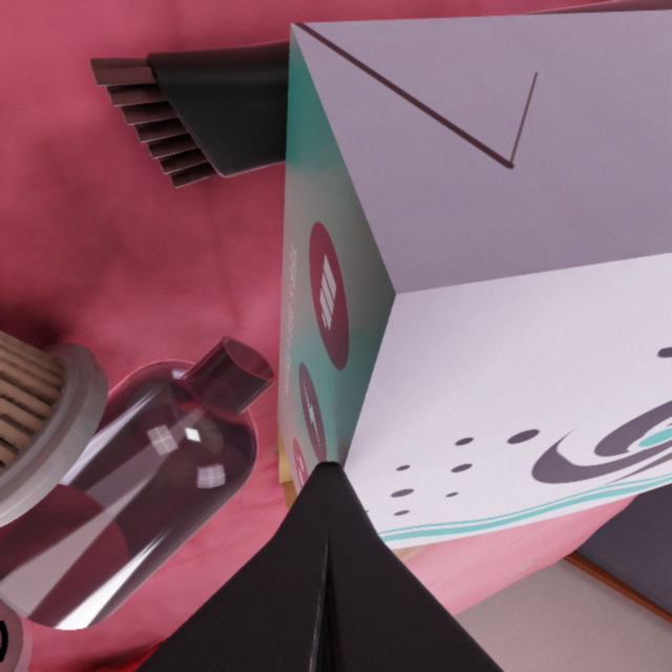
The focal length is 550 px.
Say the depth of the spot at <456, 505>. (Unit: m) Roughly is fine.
About 0.16 meters
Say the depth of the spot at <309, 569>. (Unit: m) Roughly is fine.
About 0.07 meters
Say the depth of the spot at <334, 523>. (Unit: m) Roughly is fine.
About 0.08 meters
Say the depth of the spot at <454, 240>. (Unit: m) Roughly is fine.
About 0.07 meters
